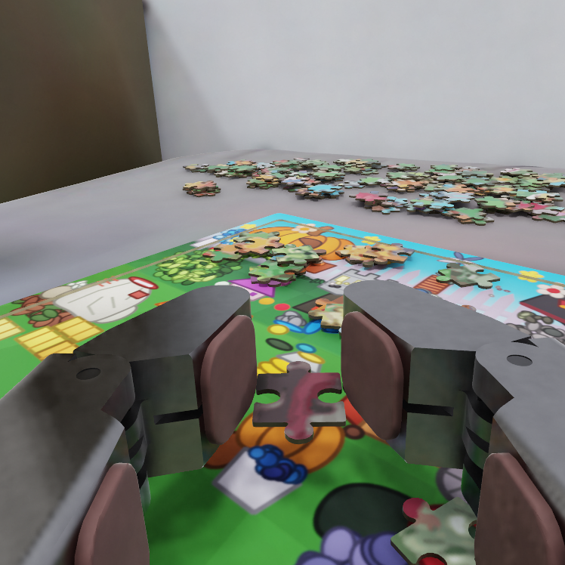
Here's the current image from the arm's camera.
[request] ok so pixel (387, 465) and pixel (98, 50), which one is further away from the camera in this shot
[reply] Pixel (98, 50)
[request] Judging from the image, how far is pixel (98, 50) from pixel (245, 495) in centimetres?
[reply] 75.6 centimetres
[request] Depth reading at pixel (302, 304) in centimetres?
[reply] 27.3 centimetres
[request] How far is pixel (245, 495) from me, looking through this camera in centimetres?
[reply] 15.4 centimetres
[request] Give me the range from the camera to pixel (233, 388). Answer in centimetres.
[reply] 13.5 centimetres
[request] How much more distant from the viewpoint is pixel (399, 238) than pixel (341, 353) in centimetres?
[reply] 22.5 centimetres
[request] Tell me the distance between pixel (399, 238) and pixel (387, 465). Answer in centimetres.
[reply] 23.7 centimetres
